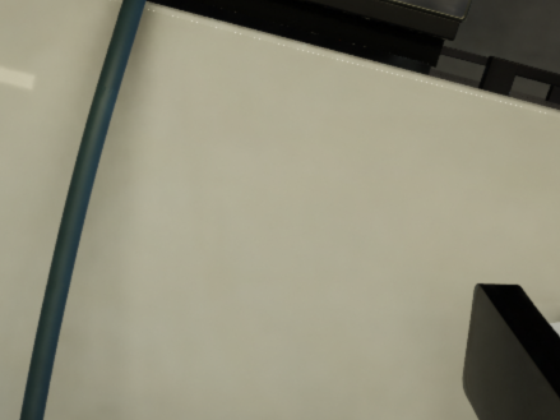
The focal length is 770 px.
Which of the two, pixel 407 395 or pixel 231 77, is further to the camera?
pixel 407 395

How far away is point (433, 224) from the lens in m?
0.34

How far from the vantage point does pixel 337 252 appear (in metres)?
0.34

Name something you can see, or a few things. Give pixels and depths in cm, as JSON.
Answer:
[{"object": "blue cord", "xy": [84, 172], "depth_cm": 27.9}]

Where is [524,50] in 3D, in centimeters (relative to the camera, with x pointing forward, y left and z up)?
(119.6, -36.4, 23.8)

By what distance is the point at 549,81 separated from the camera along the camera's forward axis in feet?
2.19

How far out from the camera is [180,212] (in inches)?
12.87

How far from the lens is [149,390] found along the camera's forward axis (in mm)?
348

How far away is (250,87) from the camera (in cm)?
31.6

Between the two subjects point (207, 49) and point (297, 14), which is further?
point (297, 14)

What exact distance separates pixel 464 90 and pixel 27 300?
20.6cm

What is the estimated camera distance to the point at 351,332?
1.141 ft

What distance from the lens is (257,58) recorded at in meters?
0.31

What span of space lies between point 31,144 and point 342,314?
15.3 centimetres

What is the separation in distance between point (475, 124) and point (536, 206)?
4.5cm

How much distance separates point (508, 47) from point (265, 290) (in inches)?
37.87

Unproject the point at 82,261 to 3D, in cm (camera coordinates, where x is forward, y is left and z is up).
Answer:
(32.9, 8.6, -2.2)

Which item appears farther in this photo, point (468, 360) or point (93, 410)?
point (93, 410)
